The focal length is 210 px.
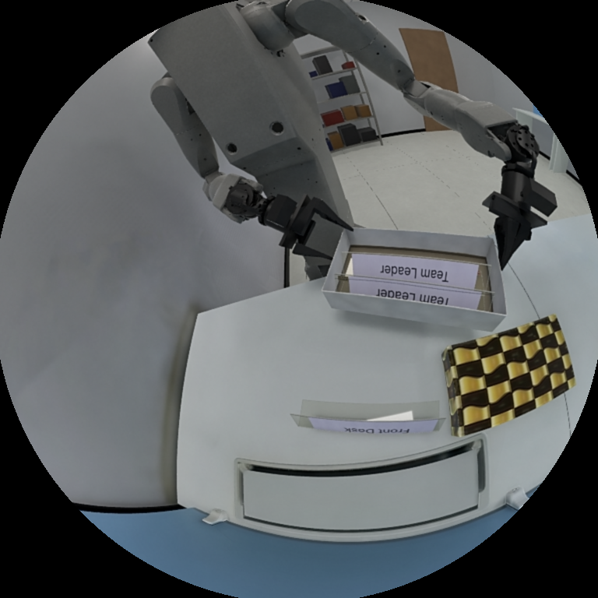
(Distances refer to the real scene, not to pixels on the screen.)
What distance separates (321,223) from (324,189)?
4.58 inches

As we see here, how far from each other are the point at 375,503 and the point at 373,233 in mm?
473

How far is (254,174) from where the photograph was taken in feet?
1.552

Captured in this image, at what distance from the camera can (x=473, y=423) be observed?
194mm

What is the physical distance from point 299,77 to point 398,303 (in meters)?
0.603

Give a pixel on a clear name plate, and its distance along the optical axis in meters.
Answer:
[318, 411], 0.345 meters

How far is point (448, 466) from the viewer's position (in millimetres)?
199

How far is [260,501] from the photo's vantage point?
0.267 metres

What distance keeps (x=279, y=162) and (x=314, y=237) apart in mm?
274

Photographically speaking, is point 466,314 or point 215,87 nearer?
point 466,314

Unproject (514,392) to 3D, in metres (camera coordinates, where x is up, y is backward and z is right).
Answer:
(-0.147, -0.180, 0.338)

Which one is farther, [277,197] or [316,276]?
[316,276]

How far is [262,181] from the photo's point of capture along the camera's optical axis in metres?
0.503

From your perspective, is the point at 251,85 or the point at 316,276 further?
the point at 316,276

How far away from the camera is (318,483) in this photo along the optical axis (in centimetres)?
26.4

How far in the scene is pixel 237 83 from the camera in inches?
9.11

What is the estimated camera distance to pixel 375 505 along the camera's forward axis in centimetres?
20.7

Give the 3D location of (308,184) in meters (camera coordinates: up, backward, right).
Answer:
(0.292, -0.484, 0.025)
